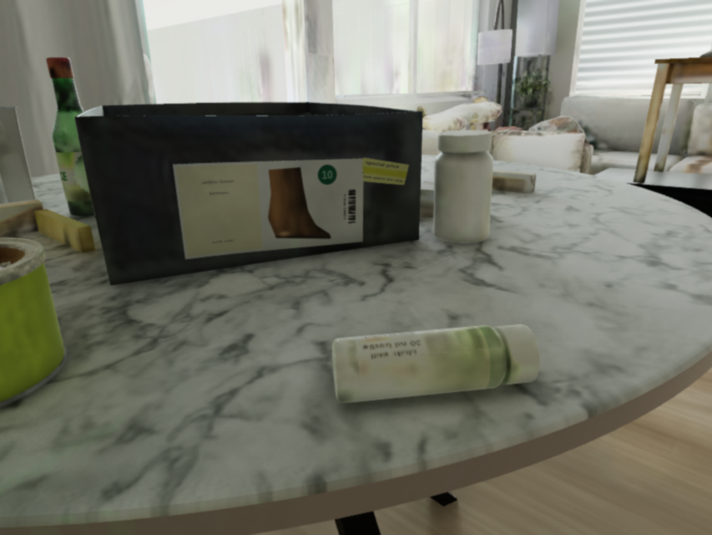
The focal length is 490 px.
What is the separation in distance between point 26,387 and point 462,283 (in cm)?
27.0

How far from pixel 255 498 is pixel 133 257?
0.252 meters

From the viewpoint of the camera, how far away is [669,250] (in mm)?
421

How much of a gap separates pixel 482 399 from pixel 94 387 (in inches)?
7.31

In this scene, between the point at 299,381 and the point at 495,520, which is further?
the point at 495,520

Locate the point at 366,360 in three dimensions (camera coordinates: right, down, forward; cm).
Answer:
(0.4, 4.0, 21.2)

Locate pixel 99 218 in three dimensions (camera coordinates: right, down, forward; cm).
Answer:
(-18.5, -3.5, 35.1)

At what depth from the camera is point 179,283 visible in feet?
1.208

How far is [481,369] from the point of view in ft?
0.713

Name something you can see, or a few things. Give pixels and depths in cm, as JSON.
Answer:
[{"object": "open box", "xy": [180, 204], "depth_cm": 37.0}, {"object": "small bottle", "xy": [489, 359], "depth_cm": 21.8}, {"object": "white plastic bottle", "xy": [460, 223], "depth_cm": 44.3}]

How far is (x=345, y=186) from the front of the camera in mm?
419

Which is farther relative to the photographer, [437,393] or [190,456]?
[437,393]

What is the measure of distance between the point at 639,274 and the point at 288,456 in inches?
11.93

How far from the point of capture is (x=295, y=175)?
0.398 meters

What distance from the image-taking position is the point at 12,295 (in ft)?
0.726

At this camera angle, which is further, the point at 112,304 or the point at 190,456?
the point at 112,304

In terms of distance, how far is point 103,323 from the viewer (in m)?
0.305

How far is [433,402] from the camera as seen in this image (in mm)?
223
